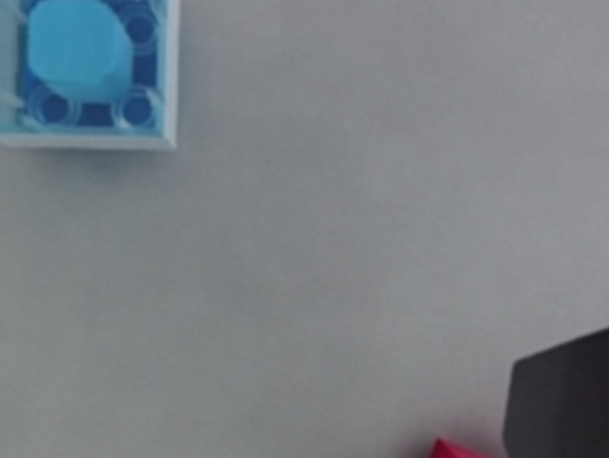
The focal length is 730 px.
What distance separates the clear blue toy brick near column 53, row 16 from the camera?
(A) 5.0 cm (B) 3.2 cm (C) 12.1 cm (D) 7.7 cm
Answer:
C
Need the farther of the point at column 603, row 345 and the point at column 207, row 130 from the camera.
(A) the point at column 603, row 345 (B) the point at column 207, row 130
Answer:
B
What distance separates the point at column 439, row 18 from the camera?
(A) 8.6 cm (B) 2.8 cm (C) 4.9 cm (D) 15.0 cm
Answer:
D
